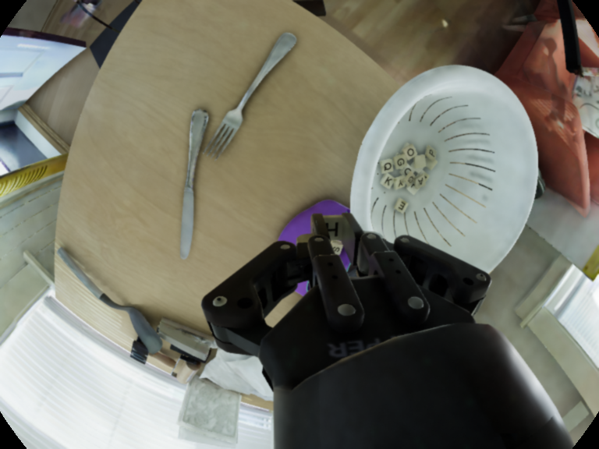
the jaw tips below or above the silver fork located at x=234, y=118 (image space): Below.
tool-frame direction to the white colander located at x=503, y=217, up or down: Down.
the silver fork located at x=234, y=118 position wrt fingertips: Left 102 mm; up 78 mm; forward 189 mm.
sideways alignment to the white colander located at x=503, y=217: Right 260 mm.
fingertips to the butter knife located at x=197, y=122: Left 156 mm; up 78 mm; forward 186 mm.
